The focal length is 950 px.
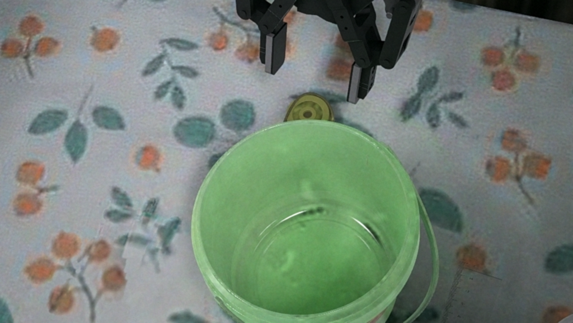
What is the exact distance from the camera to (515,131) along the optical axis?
747mm

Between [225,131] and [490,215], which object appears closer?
[490,215]

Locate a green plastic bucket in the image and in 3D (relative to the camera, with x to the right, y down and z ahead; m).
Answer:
(285, 183), at (-0.001, 0.016, 0.699)

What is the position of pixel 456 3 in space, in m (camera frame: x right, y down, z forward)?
(0.144, -0.133, 0.806)

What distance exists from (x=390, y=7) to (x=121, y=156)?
259 millimetres

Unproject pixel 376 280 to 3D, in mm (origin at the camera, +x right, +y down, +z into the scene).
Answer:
(67, 88, 703)

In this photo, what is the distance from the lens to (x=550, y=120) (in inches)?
29.44

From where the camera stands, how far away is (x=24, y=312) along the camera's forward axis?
0.722 metres

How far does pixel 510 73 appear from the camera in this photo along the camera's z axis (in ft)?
2.527

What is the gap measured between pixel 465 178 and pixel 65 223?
31.4cm

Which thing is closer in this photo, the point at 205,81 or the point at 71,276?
the point at 71,276

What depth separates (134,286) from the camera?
72.2cm

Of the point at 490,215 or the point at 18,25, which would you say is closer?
the point at 490,215

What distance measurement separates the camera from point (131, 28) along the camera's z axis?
82.9 centimetres

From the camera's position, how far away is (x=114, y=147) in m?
0.778

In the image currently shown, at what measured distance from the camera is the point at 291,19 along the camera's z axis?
816mm

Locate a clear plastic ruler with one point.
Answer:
[477, 300]

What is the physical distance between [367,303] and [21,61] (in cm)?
41.2

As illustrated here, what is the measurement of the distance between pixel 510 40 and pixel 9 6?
439mm
